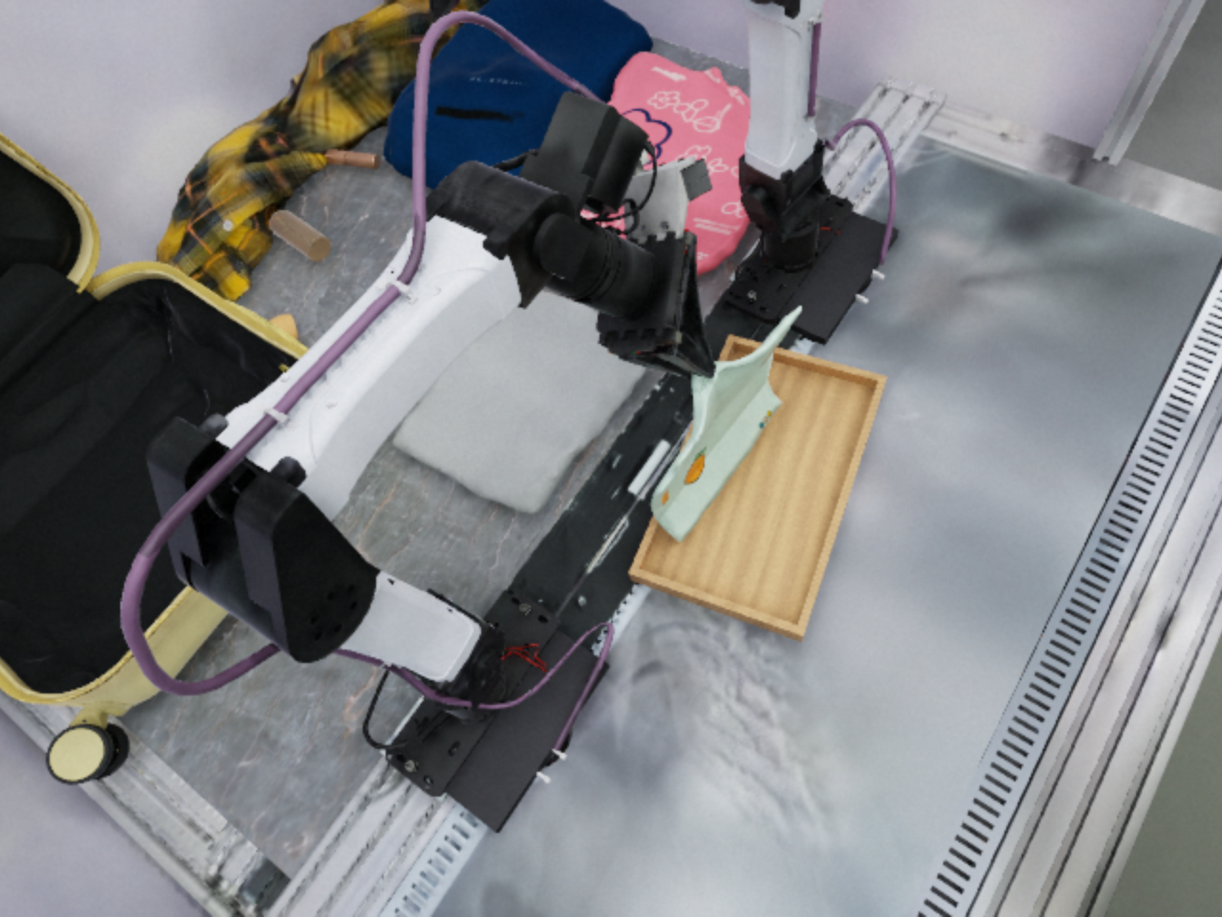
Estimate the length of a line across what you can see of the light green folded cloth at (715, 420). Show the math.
True span ≈ 21.7 cm
Opposite edges: (654, 515), (781, 321)
Span in pixels = √((781 - 654)² + (515 - 321)²) = 232 px
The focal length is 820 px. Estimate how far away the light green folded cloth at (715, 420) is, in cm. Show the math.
Distance from the camera = focal length × true span / span in pixels = 820 × 21.7 / 232 = 76.7 cm
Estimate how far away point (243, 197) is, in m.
1.079
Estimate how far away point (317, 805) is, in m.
0.790
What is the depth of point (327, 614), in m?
0.449
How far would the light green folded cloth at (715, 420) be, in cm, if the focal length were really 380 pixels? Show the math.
Distance from the camera = focal length × true span / span in pixels = 380 × 21.7 / 232 = 35.5 cm
